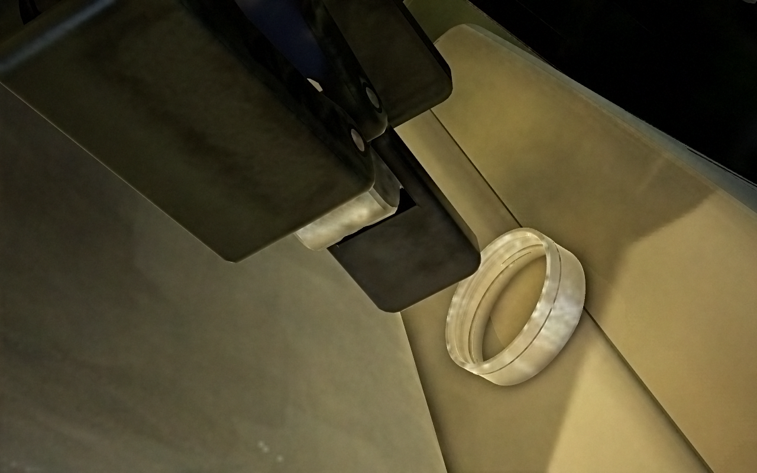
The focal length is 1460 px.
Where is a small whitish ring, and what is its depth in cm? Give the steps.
Position in the image: (516, 267)
Edges: (472, 372), (559, 245)
Span in the image = sqrt((559 - 472)^2 + (372 - 245)^2) = 154 px
Real span ≈ 3.2 cm
Depth = focal length * real span / span in the image = 1460 * 3.2 / 154 = 30.3 cm
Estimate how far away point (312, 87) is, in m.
0.215
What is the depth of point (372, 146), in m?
0.247
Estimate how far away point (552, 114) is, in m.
0.360
